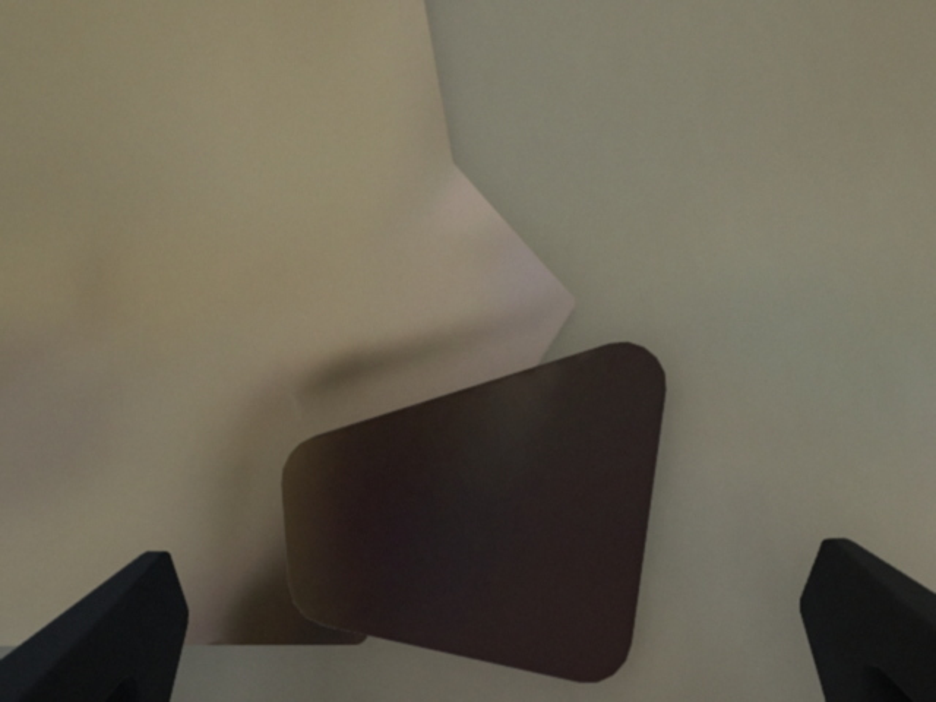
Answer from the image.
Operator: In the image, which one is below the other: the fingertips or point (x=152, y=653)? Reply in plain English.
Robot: In the image, point (x=152, y=653) is below the fingertips.
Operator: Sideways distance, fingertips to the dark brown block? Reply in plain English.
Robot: Roughly 6 mm right.
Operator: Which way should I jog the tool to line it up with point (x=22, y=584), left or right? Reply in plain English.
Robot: Hmm, left.
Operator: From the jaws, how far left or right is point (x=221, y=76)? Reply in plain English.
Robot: Should be 60 mm left.
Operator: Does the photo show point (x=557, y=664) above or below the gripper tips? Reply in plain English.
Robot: Point (x=557, y=664) appears below the gripper tips in the photo.
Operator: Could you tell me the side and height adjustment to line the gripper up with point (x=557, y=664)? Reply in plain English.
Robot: Slide 12 mm right and 28 mm down.
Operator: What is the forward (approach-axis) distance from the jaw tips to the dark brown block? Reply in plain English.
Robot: 19 mm in the pointing direction.
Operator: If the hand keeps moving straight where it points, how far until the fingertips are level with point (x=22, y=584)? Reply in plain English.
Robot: About 19 mm.
